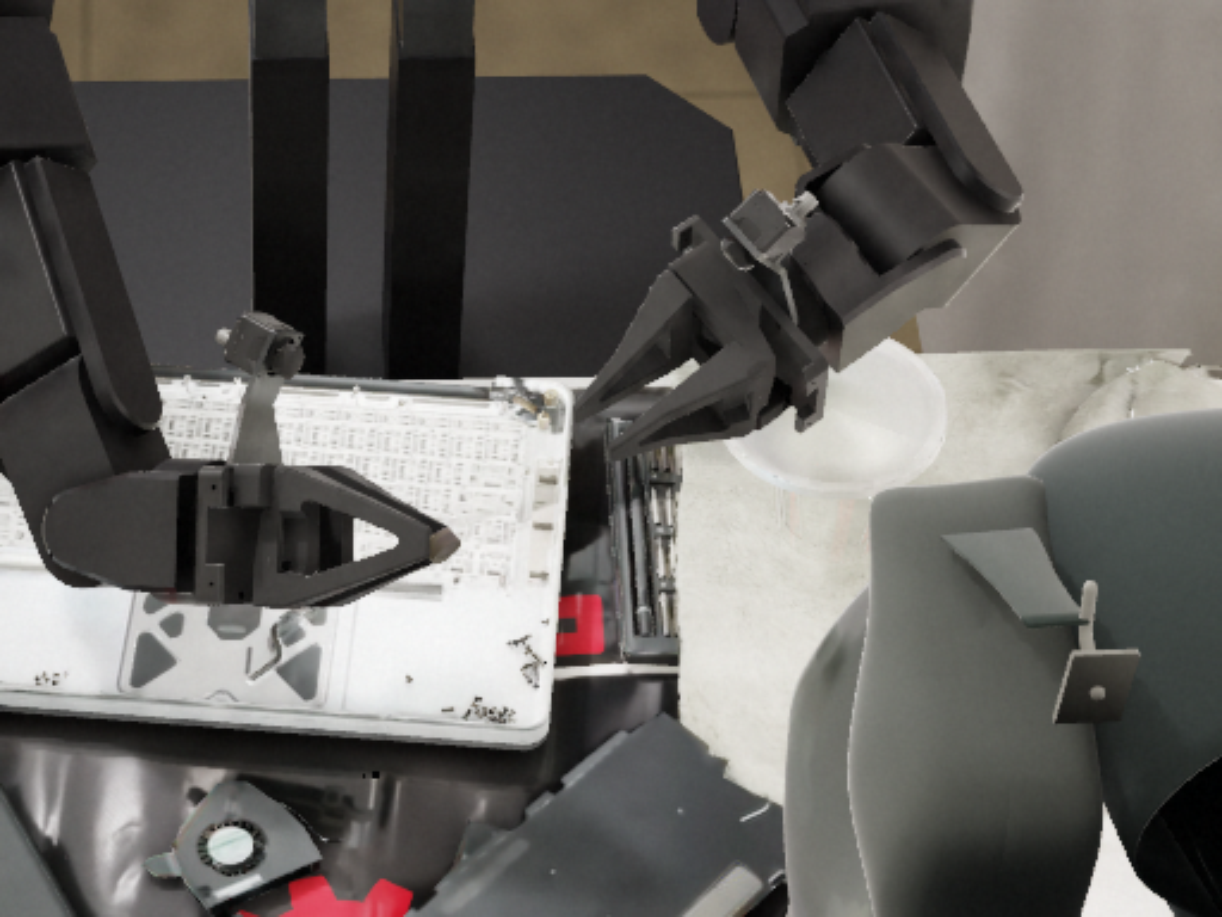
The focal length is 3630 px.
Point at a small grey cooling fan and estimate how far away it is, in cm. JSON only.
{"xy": [247, 839], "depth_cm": 175.7}
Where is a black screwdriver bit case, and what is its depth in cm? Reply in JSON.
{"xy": [633, 624], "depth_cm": 186.0}
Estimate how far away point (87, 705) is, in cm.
179.4
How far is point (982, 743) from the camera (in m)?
1.279
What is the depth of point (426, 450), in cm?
191.5
